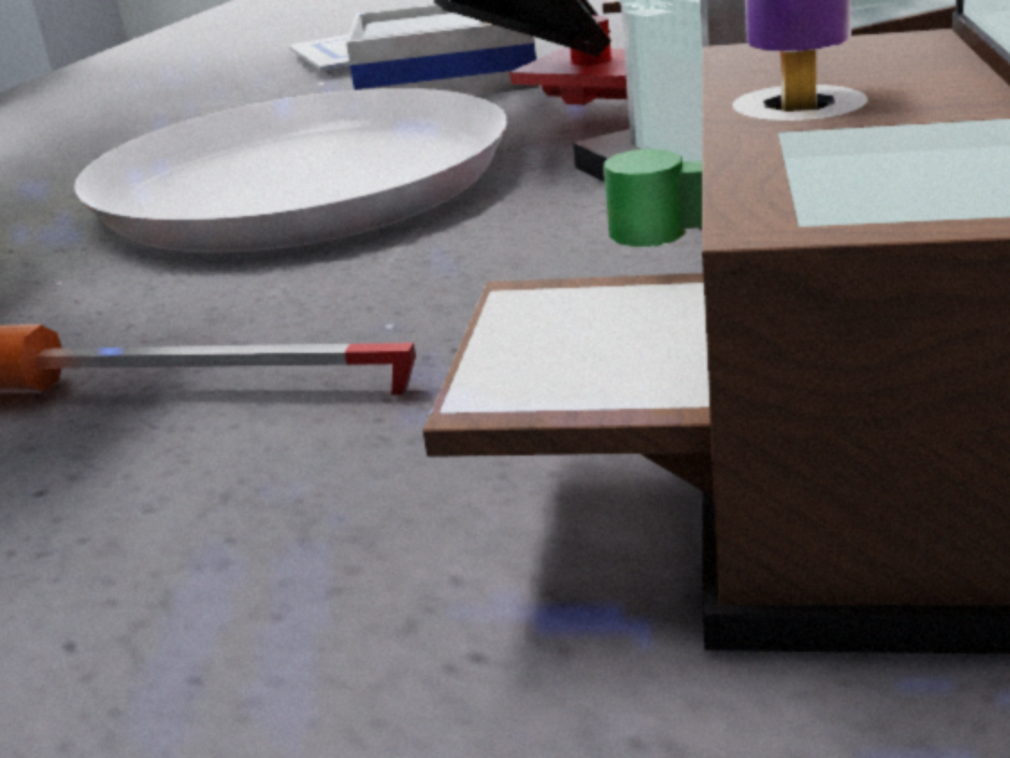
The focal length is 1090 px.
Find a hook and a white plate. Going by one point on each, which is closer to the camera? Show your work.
Hook: at (35, 369), depth: about 32.4 cm
White plate: at (333, 175), depth: about 49.7 cm
Depths: 32.4 < 49.7
Closer: hook
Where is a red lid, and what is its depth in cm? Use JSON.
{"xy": [559, 69], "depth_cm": 52.9}
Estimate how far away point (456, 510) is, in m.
0.254
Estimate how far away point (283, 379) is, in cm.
32.4
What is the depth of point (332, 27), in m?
0.883
